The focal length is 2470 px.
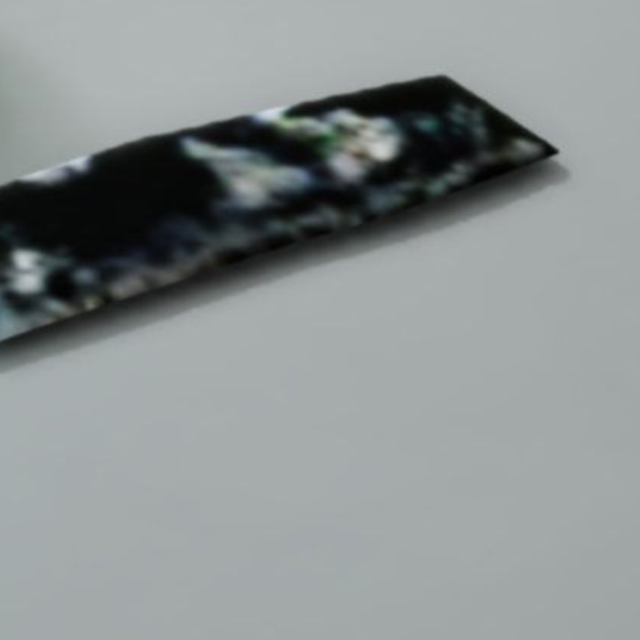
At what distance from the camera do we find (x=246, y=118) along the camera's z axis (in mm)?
405

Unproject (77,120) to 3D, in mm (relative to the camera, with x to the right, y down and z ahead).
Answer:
(-40, -33, 410)

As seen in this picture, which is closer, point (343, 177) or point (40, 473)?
point (40, 473)

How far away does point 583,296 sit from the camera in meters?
0.373

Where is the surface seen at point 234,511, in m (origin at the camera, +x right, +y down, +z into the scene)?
(-0.011, 0.025, 0.323)

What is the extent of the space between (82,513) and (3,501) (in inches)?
0.41

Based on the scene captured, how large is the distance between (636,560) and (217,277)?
8.5 centimetres

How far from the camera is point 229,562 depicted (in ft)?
1.029

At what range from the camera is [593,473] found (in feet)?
1.098

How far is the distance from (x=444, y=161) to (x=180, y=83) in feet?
0.176

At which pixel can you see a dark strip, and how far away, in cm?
(20,263), 36.2 cm

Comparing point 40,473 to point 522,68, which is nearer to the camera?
point 40,473

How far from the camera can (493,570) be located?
316mm

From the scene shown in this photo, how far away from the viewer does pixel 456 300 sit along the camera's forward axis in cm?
37.0

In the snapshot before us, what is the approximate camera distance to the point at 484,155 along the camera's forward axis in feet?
1.310

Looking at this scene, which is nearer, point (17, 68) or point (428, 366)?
point (428, 366)

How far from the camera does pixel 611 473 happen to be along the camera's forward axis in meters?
0.335

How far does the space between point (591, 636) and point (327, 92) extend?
14.5 centimetres
